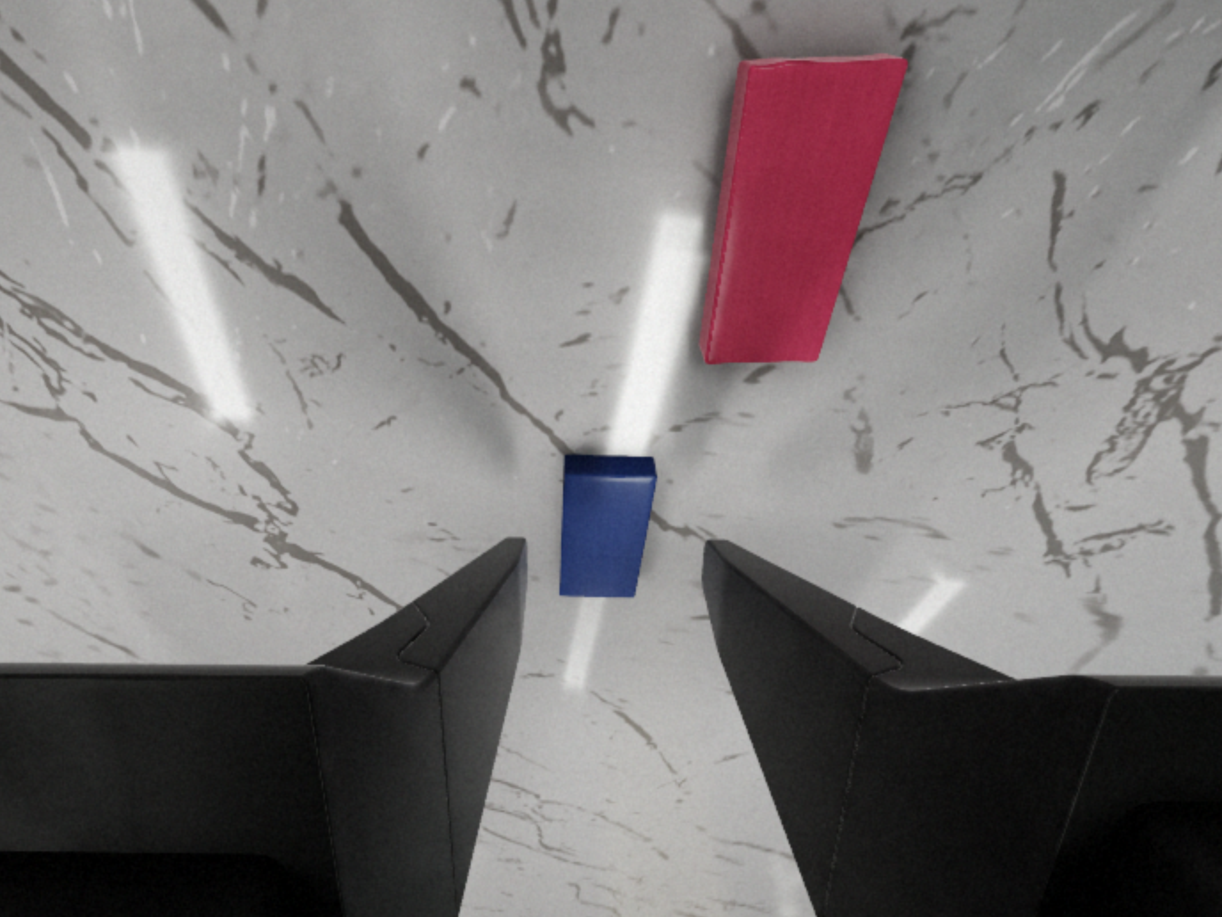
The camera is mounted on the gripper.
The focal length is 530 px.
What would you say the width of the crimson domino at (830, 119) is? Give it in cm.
2.1 cm.

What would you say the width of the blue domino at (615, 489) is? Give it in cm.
2.0 cm.

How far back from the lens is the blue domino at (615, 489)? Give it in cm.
11.3 cm.

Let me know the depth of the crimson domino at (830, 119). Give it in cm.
7.0 cm.

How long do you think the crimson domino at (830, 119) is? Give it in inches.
1.7 in.

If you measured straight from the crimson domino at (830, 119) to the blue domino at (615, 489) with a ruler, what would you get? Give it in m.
0.073 m.

